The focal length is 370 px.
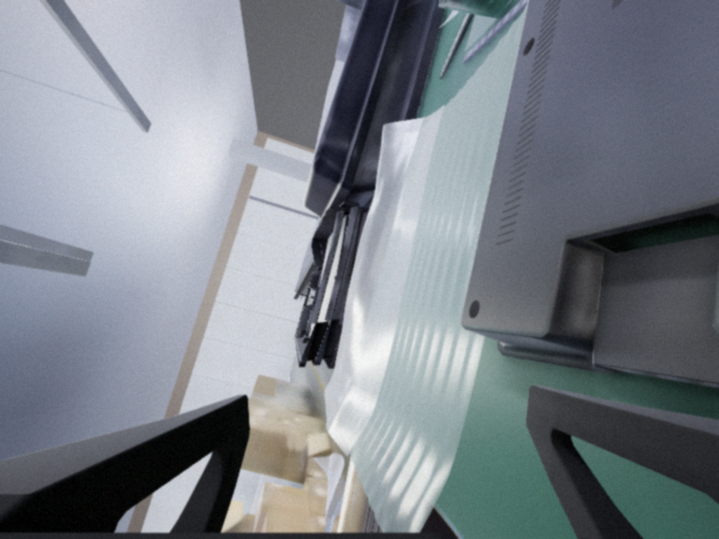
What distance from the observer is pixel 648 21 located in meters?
0.154

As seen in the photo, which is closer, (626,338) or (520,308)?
(626,338)

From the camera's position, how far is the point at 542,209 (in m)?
0.186

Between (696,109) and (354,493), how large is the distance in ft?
2.635

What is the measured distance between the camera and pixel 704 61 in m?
0.125

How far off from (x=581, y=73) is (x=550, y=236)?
0.288 ft

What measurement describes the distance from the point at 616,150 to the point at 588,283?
5.6cm

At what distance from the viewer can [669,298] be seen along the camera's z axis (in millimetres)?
132

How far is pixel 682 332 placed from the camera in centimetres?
12.5

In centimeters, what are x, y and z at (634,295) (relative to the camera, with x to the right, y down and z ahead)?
(10.9, 1.0, 14.6)

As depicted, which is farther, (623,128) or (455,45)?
(455,45)

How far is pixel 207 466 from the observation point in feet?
0.328

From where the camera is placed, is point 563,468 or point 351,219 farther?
point 351,219

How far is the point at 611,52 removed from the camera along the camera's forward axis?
170 millimetres

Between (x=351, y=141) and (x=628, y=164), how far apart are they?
22.56 inches

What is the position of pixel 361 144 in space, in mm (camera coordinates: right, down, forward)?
(4, -225, 665)

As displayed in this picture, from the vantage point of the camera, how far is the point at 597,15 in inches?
7.43
